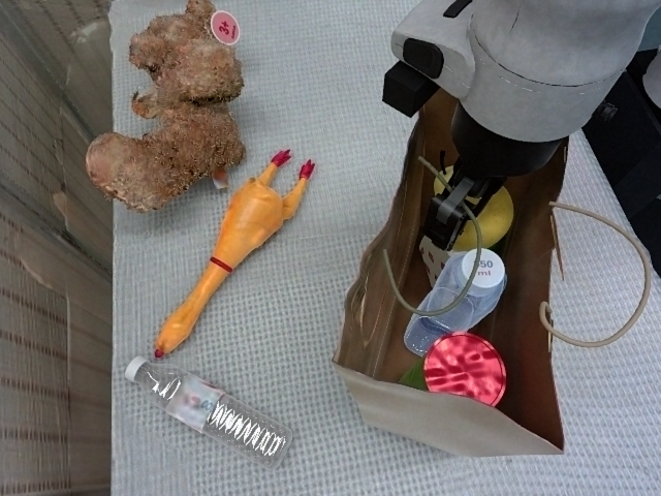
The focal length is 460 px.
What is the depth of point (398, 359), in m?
0.578
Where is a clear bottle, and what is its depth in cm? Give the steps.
Position in the image: (181, 396)
Opposite edges: (137, 370), (285, 453)
Span in the image = √((285 − 137)² + (453 − 370)²) = 170 px
Actual span ≈ 19.6 cm
Distance from the camera = focal length × actual span / span in the image = 460 × 19.6 / 170 = 53.0 cm
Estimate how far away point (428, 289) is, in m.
0.615
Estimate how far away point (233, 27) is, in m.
0.691
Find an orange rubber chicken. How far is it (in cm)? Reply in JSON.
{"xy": [262, 212], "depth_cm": 60.7}
